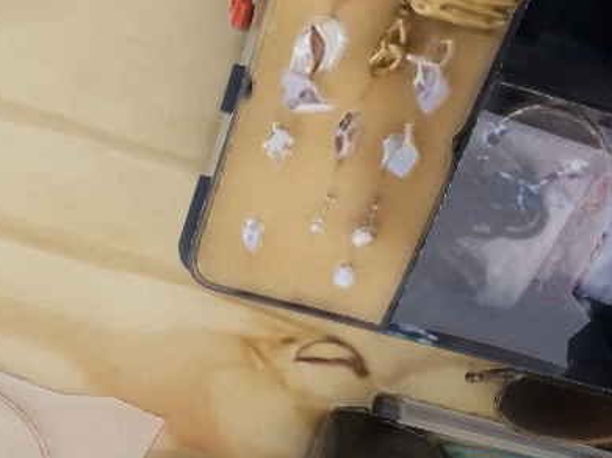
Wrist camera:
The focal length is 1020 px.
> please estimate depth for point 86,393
Approximately 330 mm.
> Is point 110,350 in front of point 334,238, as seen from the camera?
No.
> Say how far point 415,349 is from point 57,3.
Approximately 154 mm.
